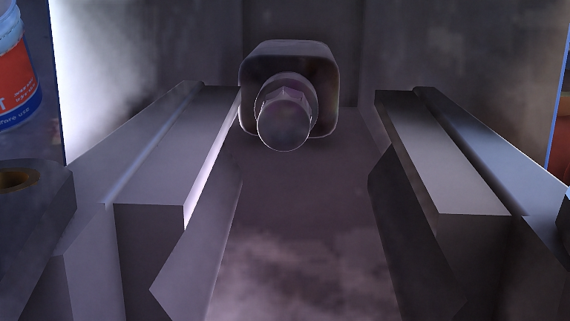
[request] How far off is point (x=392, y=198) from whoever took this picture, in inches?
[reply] 3.6 inches.
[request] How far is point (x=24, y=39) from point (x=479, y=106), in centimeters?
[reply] 145.2 centimeters.
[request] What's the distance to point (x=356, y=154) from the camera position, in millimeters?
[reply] 212 millimeters.
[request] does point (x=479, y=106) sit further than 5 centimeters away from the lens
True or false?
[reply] True.
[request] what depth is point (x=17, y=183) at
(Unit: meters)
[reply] 0.049 meters.
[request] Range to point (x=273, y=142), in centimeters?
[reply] 17.2 centimeters.
